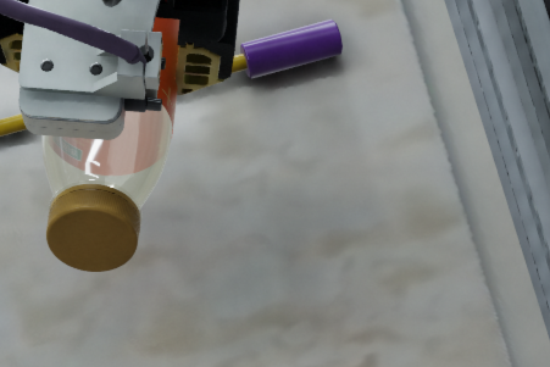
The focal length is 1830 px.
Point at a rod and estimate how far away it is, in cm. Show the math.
Location: (261, 60)
Edges: (280, 32), (290, 67)
Span in the image = √((290 - 280)² + (67 - 32)²) = 36 px
Real span ≈ 1.9 cm
Depth = focal length · real span / span in the image = 1830 · 1.9 / 36 = 96.6 cm
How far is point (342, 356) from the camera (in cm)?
91.7
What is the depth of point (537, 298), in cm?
94.5
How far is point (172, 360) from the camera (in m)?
0.913
